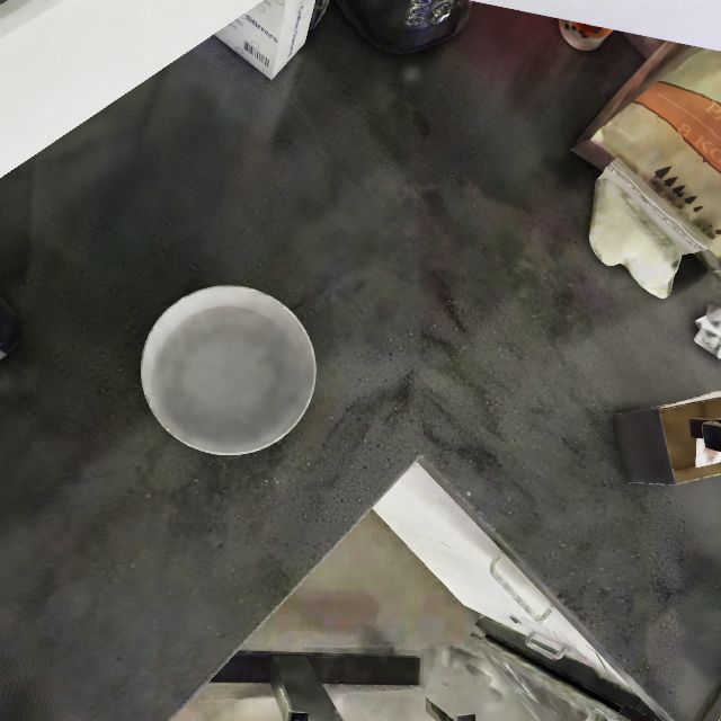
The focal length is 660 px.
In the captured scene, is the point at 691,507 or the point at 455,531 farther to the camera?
the point at 455,531

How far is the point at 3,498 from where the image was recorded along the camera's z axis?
2.115 ft

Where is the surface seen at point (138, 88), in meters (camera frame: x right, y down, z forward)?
(-0.253, -0.310, 0.746)

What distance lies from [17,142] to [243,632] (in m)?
0.564

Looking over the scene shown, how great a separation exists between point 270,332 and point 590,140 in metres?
0.468

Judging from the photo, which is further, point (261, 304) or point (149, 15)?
point (261, 304)

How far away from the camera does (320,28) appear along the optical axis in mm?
813

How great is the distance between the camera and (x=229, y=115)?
76.6 cm

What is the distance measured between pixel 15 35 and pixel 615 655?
82.4 centimetres

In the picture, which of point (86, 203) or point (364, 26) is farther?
point (364, 26)

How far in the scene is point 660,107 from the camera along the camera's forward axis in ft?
2.396

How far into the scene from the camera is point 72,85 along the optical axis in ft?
0.778

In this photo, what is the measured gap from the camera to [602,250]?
83.6cm

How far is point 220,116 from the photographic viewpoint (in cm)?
76.3

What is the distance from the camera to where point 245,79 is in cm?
77.9

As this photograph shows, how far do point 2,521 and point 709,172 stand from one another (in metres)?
0.845

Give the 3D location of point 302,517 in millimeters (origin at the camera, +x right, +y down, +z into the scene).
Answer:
(-63, 170, 708)

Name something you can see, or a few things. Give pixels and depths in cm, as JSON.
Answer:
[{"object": "bowl", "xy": [225, 364], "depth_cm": 71.4}]
